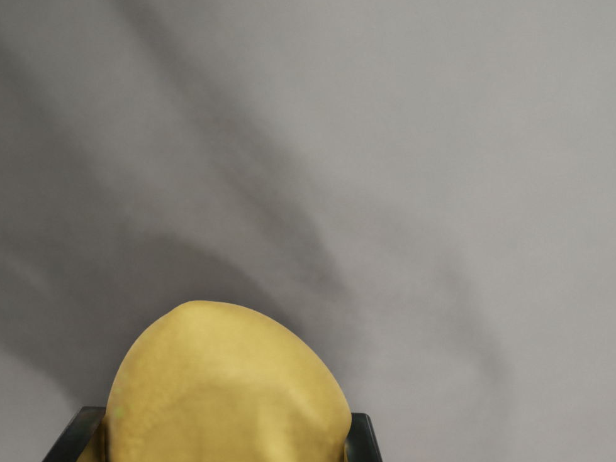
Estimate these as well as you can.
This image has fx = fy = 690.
Could you check which is nearer to the camera, the point at x=534, y=347 or the point at x=84, y=417?
The point at x=84, y=417
please estimate depth for the point at x=173, y=17
5.5 inches
I want to know how far the point at x=586, y=168 is from the camera.
6.2 inches
From the camera, how far is the point at x=3, y=400?
7.3 inches
From the camera, how far is the point at x=434, y=214?
6.4 inches
What distance is the point at x=16, y=347 from the camera at?
7.0 inches
